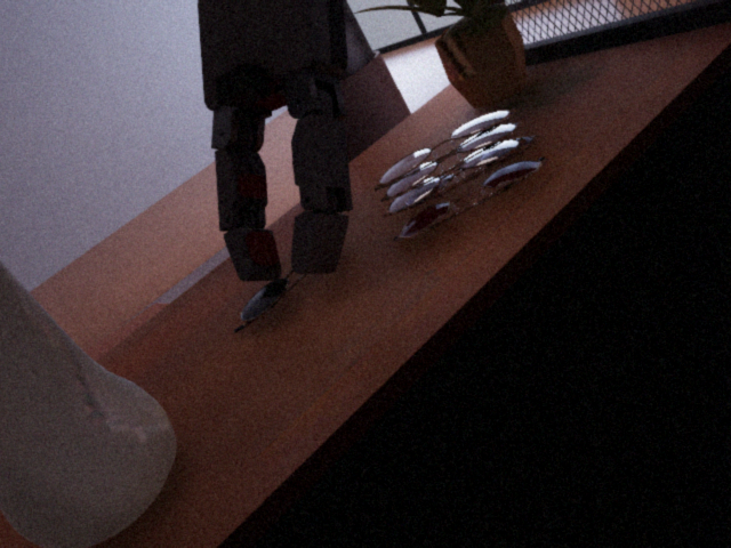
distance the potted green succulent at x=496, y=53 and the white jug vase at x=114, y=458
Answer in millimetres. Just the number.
527

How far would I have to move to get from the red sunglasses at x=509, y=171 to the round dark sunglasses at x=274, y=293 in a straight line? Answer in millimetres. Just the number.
208

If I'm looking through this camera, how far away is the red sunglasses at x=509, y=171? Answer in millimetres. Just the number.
496

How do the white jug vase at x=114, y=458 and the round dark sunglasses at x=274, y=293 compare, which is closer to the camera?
white jug vase

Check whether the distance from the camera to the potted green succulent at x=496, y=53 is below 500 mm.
No

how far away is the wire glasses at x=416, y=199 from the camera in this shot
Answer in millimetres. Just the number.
514

